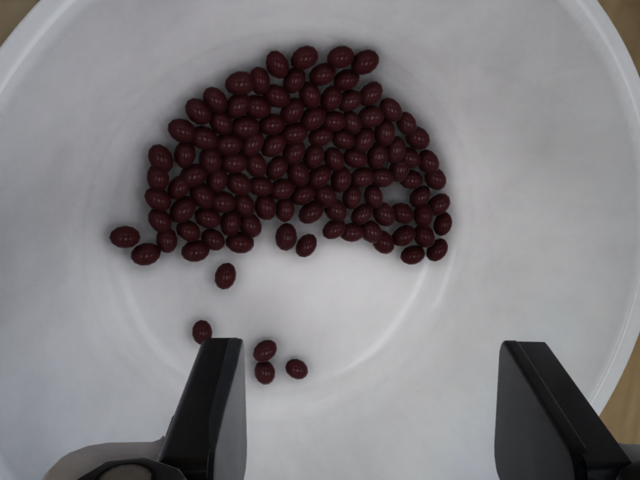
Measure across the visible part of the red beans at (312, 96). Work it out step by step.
Real size ≈ 2.0 cm
Edge pixels: (312, 46), (312, 130)
Apparent size = 130 − 46 = 84 px
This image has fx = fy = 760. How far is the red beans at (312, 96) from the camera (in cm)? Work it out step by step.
Depth = focal length × real size / apparent size = 760 × 2.0 / 84 = 18.1 cm
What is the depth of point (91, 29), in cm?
13.3
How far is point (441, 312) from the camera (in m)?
0.215
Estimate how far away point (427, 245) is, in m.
0.206
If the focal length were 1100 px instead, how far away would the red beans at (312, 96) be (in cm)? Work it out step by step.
Depth = focal length × real size / apparent size = 1100 × 2.0 / 84 = 26.2 cm
